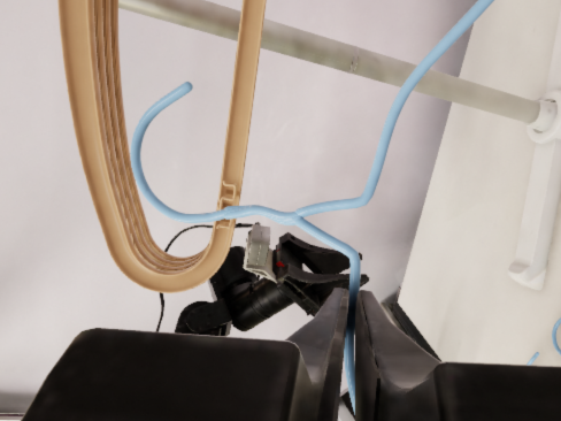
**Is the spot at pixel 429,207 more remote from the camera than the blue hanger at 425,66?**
yes

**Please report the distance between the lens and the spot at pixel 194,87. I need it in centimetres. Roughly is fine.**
approximately 73 centimetres

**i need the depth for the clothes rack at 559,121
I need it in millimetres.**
approximately 385 millimetres

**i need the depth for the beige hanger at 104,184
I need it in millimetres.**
approximately 261 millimetres

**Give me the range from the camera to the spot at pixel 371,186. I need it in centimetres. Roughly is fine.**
approximately 14 centimetres

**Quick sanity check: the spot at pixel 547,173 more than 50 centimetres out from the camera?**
no

